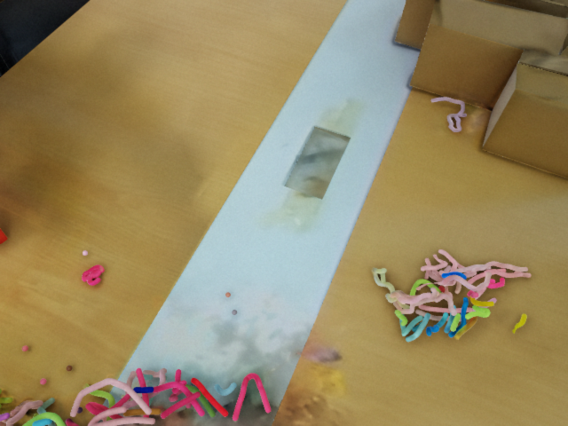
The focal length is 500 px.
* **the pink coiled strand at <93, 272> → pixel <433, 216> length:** 20.2 inches.
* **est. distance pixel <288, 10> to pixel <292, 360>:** 30.4 inches.
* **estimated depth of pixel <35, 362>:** 24.4 inches.
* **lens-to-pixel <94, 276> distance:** 26.9 inches.
